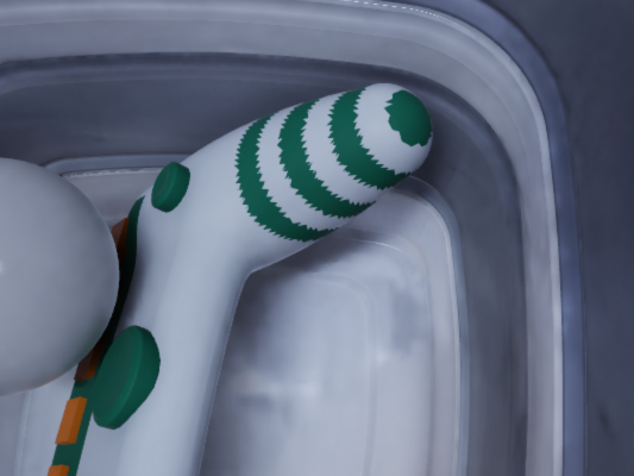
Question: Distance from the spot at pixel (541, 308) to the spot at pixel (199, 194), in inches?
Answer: 3.7 inches

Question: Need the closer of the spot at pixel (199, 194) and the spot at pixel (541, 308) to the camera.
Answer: the spot at pixel (541, 308)

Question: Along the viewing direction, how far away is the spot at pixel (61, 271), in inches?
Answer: 7.1 inches

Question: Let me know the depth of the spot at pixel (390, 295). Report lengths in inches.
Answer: 10.5 inches

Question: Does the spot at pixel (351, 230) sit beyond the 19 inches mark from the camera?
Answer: no

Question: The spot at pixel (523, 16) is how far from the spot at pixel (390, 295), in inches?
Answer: 4.9 inches

